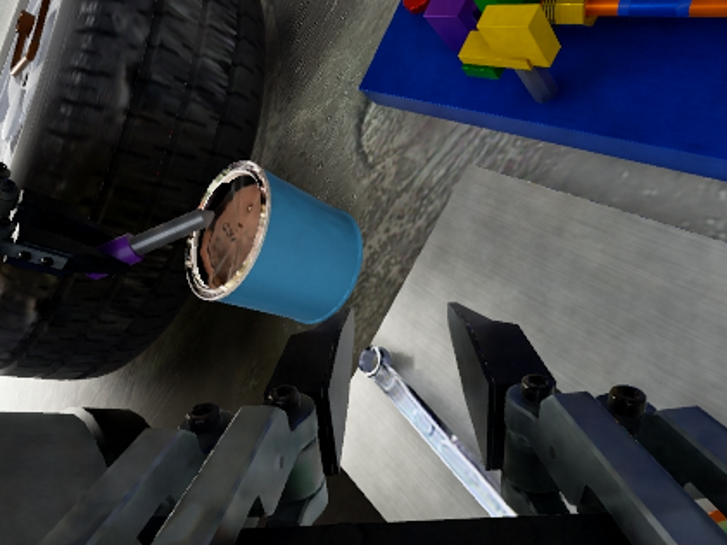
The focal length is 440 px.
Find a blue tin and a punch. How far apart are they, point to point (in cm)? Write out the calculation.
Blue tin: at (259, 249), depth ≈ 26.8 cm
Punch: at (128, 250), depth ≈ 26.9 cm
Difference in the image plane ≈ 8.0 cm
Depth difference = 26.9 - 26.8 = 0.1 cm
Distance = sqrt(difference in the image plane^2 + depth difference^2) = sqrt(8.0^2 + 0.1^2) = 8.0 cm
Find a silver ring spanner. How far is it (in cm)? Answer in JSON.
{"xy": [453, 457], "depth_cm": 21.3}
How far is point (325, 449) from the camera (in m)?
0.088
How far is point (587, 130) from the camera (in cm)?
21.7
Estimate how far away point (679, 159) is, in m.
0.196
